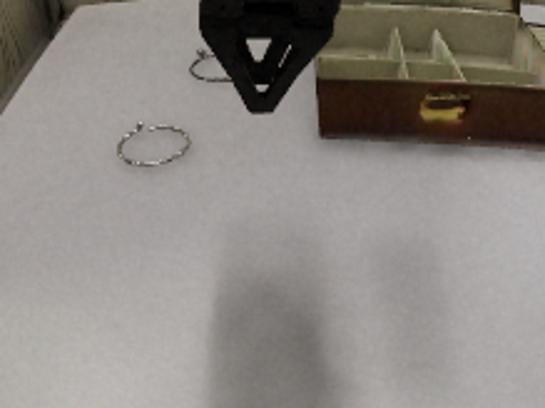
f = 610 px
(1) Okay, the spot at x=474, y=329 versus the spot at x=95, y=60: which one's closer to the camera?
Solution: spot at x=474, y=329
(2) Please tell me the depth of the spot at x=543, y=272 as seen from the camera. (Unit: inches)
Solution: 16.7
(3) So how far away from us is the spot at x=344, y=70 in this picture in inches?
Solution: 23.8
